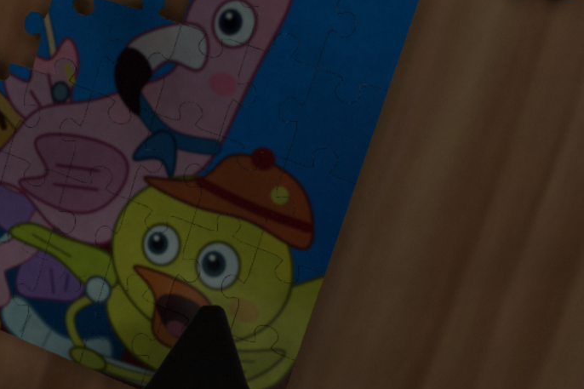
Robot, how far forward along the gripper's axis is the partly built cartoon jigsaw puzzle near (186, 240) from your fingertips (inches)?
Answer: approximately 0.6 inches
Robot, how far forward along the gripper's axis is the point at (541, 169) from your fingertips (inches)?
Answer: approximately 0.4 inches
Robot, how far forward along the gripper's axis is the point at (419, 46) from your fingertips (inches)?
Answer: approximately 0.9 inches
Robot, how far forward along the gripper's axis is the point at (476, 28) from your fingertips (inches)?
Answer: approximately 0.9 inches
